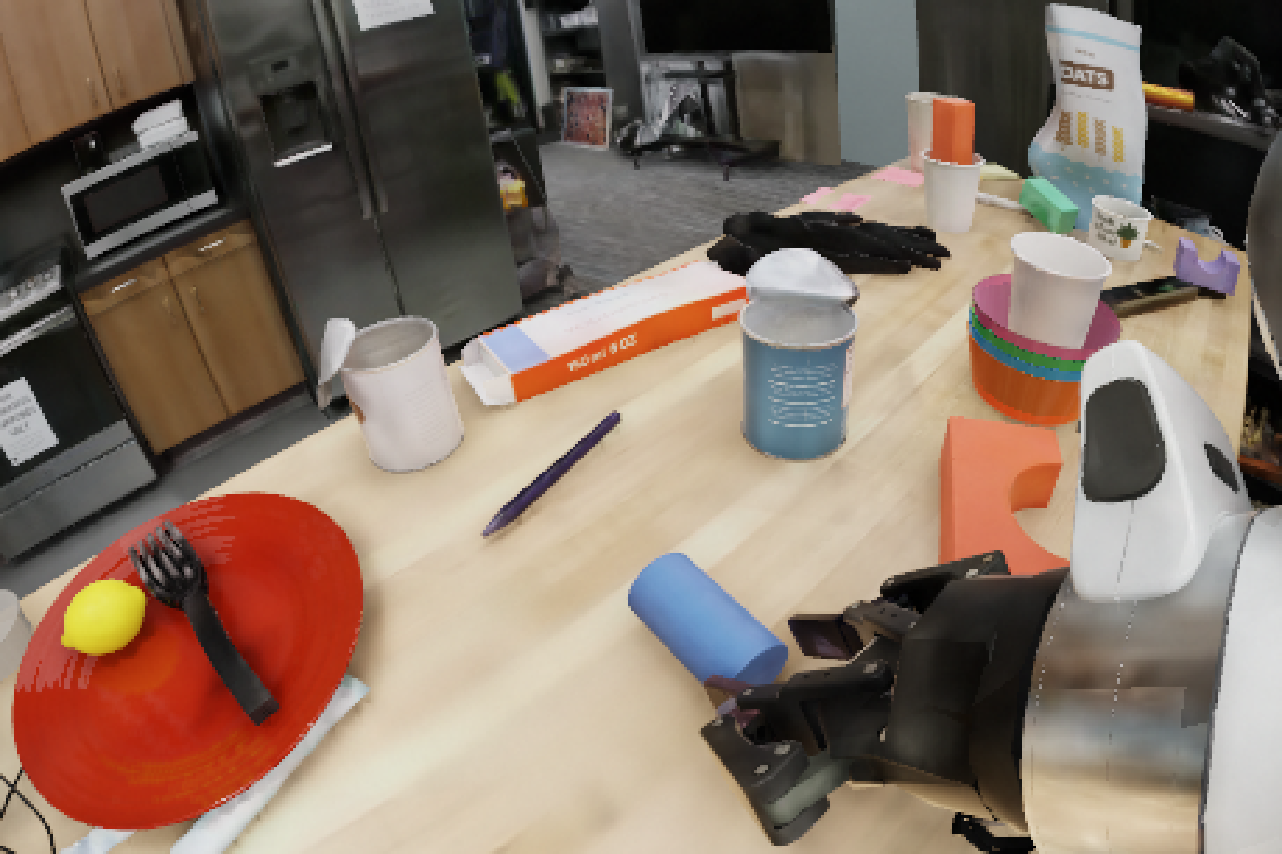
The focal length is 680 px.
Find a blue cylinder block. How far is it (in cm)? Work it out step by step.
Position in the image: (671, 579)
Edges: (678, 658), (733, 597)
Apparent size = sqrt((733 - 678)**2 + (658 - 597)**2) = 82 px
Physical size ~ 3.8 cm
Depth = focal length * physical size / apparent size = 680 * 3.8 / 82 = 31.5 cm
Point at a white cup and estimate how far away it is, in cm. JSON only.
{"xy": [1040, 308], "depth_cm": 37.2}
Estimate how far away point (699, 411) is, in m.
0.488
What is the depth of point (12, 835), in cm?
25.4
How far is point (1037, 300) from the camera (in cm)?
37.1
